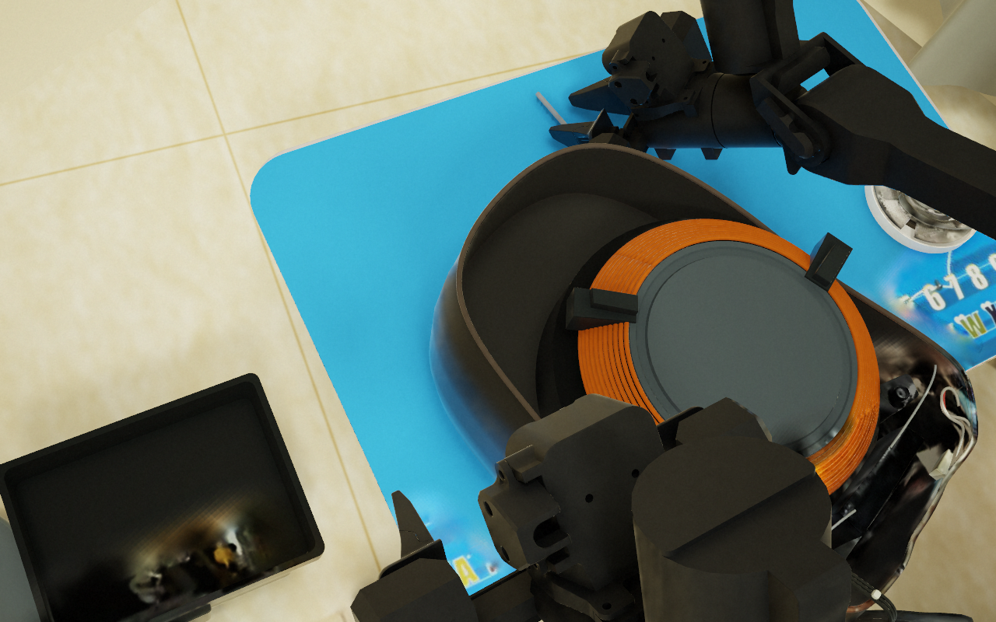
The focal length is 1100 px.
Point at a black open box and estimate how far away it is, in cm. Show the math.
Pixel: (211, 538)
Opposite edges: (25, 571), (295, 471)
Apparent size = √((295 - 25)² + (571 - 471)²) = 288 px
Physical size ≈ 22.1 cm
Distance from the camera = focal length × physical size / apparent size = 1100 × 22.1 / 288 = 84.4 cm
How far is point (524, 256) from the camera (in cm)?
75.9
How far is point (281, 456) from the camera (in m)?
0.929
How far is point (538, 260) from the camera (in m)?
0.760
